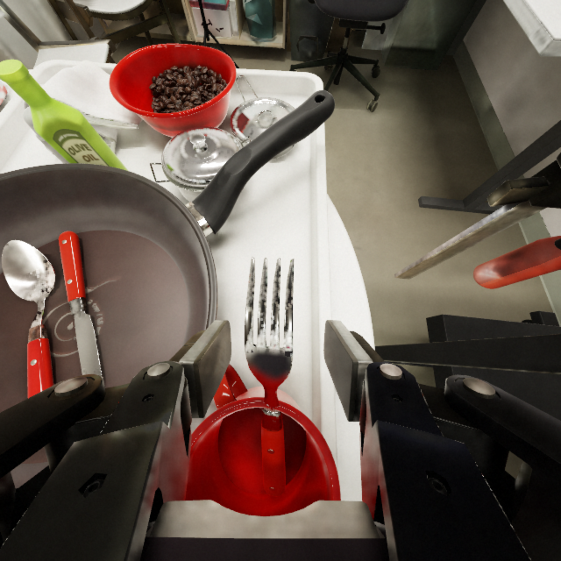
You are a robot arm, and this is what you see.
* **distance from camera to the red handled utensil @ (30, 281):** 212 mm
* **true distance the fork @ (280, 362) to the red handled utensil @ (30, 281):** 290 mm
* **the green bottle @ (71, 133) distance from viewpoint:** 198 mm
* **spatial distance the table knife @ (76, 287) to the office chair @ (376, 10):** 1741 mm
* **distance camera to the spot at pixel (66, 254):** 216 mm
* **distance from camera to the fork @ (280, 362):** 99 mm
